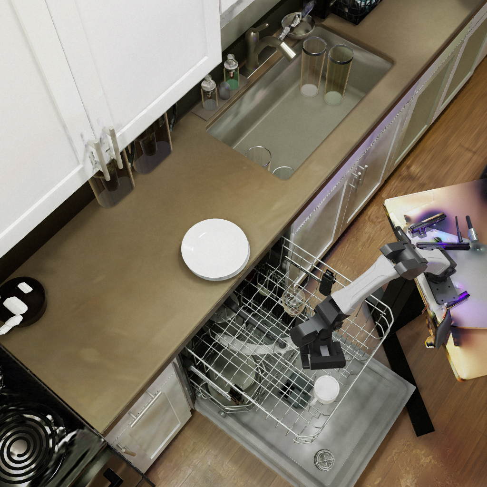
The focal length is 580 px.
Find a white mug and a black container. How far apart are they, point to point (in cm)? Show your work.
White mug: at (322, 388), depth ≈ 181.2 cm
Black container: at (24, 311), depth ≈ 166.7 cm
Offset in the image plane ≈ 91.1 cm
Depth offset = 181.2 - 166.7 = 14.5 cm
Total distance = √(offset in the image plane² + depth offset²) = √(91.1² + 14.5²) = 92.2 cm
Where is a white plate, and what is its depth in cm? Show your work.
Pixel: (207, 238)
Opposite edges: (181, 248), (248, 248)
Apparent span = 248 - 181 = 67 px
Real span ≈ 20.3 cm
Distance = focal length · real span / apparent span = 580 · 20.3 / 67 = 175.7 cm
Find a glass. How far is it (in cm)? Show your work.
Pixel: (311, 72)
Opposite edges: (312, 97), (314, 36)
Apparent span = √((314 - 312)² + (97 - 36)²) = 61 px
Real span ≈ 25.5 cm
Distance = focal length · real span / apparent span = 580 · 25.5 / 61 = 242.5 cm
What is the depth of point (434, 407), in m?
2.470
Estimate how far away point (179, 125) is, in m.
2.063
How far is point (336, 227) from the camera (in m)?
2.583
